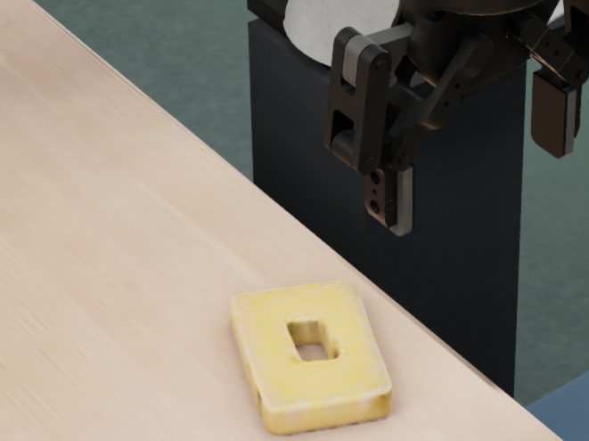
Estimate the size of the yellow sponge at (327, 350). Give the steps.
Real span ≈ 7.9 cm
Endpoints: (246, 375), (374, 336)
Span in the image = √((374 - 246)² + (375 - 336)²) = 134 px
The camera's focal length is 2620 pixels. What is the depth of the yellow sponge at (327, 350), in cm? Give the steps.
Depth = focal length × real span / span in the image = 2620 × 7.9 / 134 = 154.5 cm
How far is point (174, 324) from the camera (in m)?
1.57
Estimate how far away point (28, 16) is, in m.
1.85
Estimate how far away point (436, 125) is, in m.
1.11
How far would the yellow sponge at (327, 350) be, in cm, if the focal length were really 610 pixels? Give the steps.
Depth = focal length × real span / span in the image = 610 × 7.9 / 134 = 36.0 cm
